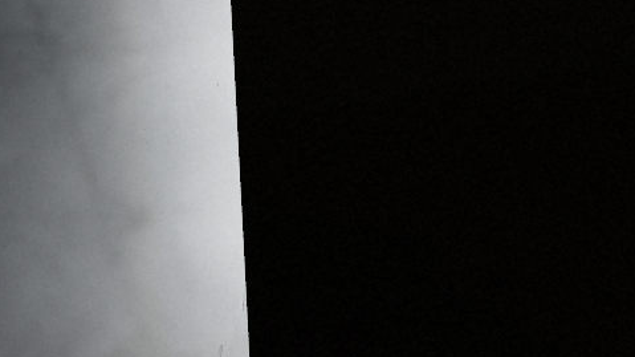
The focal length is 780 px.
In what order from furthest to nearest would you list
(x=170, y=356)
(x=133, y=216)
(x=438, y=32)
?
(x=170, y=356), (x=133, y=216), (x=438, y=32)

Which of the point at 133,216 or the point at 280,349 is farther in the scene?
the point at 133,216

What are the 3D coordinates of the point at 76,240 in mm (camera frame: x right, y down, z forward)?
(-125, 32, 414)

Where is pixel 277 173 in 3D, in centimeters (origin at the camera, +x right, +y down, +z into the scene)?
(-0.1, 0.0, 2.8)

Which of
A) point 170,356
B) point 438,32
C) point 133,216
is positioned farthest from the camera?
point 170,356

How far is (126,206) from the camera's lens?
0.491 meters

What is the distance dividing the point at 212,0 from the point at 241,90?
0.731 metres

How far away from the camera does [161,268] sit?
0.561m

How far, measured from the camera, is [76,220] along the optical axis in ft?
1.358

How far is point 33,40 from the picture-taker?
1.208 feet

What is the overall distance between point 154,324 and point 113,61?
0.185 m

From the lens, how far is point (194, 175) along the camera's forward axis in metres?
0.657

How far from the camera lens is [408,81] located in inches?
1.07

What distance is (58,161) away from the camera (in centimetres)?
39.4

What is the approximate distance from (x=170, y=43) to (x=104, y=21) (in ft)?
0.445

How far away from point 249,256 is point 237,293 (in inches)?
32.11

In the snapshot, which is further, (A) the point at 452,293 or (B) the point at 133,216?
(B) the point at 133,216

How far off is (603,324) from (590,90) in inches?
0.41

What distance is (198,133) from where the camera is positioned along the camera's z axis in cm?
67.2

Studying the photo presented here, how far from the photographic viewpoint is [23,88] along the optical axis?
357 mm

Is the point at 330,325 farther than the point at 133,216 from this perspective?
No

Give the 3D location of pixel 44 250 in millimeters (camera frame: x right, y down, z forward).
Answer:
(-128, 34, 377)
